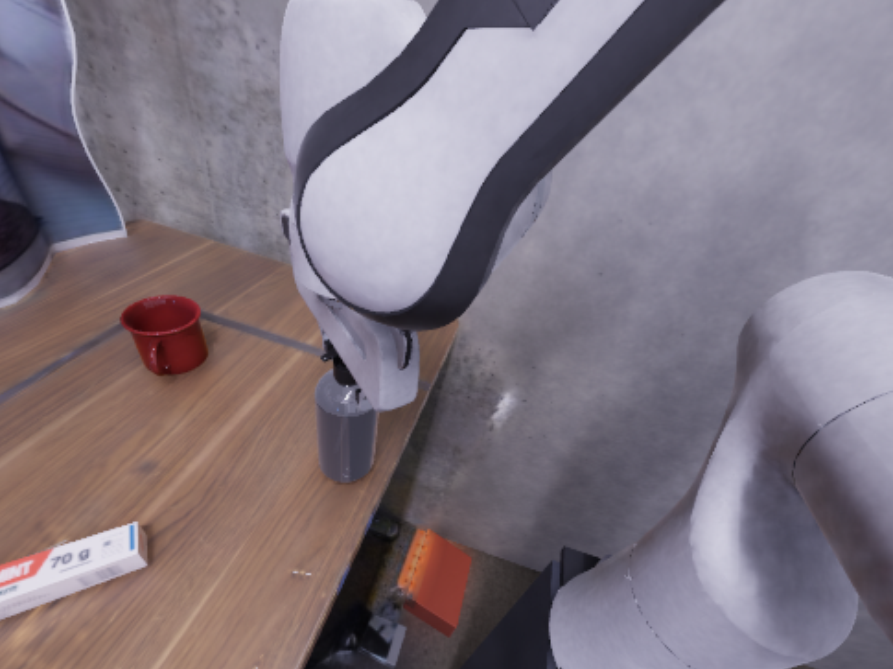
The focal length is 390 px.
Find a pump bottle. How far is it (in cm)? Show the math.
Location: (336, 441)
Edges: (316, 425), (377, 425)
Apparent size = 377 - 316 = 61 px
Actual size ≈ 6.5 cm
Depth = focal length * actual size / apparent size = 390 * 6.5 / 61 = 41.6 cm
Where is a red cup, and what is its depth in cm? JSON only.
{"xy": [162, 334], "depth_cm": 50.8}
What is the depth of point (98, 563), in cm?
35.3
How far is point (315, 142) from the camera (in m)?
0.154
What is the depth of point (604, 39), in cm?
11.2
